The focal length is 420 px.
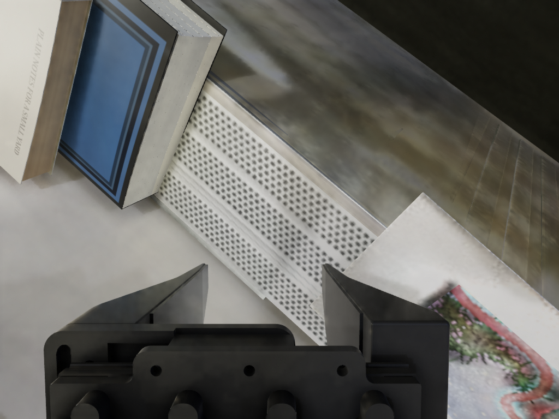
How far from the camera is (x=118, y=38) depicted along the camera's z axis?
0.232 m

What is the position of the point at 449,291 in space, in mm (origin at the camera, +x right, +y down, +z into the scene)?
(97, 47, 239)

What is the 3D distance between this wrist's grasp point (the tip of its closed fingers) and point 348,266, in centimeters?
10.0

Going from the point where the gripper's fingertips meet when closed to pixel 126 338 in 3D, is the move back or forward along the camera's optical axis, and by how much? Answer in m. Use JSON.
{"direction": "back", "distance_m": 0.085}

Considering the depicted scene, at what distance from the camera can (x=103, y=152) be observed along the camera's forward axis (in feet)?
0.925

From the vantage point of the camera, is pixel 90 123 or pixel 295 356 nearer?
pixel 295 356

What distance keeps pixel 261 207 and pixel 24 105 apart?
0.158m

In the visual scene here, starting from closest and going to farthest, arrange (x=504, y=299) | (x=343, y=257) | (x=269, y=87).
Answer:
(x=504, y=299)
(x=343, y=257)
(x=269, y=87)

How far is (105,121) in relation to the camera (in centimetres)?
26.6

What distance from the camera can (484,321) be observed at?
0.236 metres

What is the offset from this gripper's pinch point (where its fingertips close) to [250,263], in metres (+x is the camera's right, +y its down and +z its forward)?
(-0.015, 0.010, 0.128)

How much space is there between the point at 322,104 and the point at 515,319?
7.85 inches

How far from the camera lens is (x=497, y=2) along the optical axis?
624mm

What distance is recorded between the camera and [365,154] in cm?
30.4

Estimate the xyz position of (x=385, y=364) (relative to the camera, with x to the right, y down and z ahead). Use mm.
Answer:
(25, 37, 99)

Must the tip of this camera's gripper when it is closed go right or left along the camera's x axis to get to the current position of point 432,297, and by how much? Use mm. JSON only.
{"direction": "right", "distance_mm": 96}

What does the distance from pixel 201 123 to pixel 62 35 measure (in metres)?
0.094

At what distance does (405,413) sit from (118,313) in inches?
3.02

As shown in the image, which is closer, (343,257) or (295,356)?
(295,356)

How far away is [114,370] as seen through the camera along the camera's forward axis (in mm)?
96

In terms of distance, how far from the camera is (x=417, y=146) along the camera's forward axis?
1.202 feet

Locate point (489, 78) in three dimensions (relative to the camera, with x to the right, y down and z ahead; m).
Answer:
(0.335, -0.209, 0.666)

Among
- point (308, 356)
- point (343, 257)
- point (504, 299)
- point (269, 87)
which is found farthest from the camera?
point (269, 87)

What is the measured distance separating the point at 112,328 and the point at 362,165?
8.61 inches

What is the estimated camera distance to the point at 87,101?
0.266 metres

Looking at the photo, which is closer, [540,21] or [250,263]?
[250,263]

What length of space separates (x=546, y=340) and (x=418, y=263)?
2.96 inches
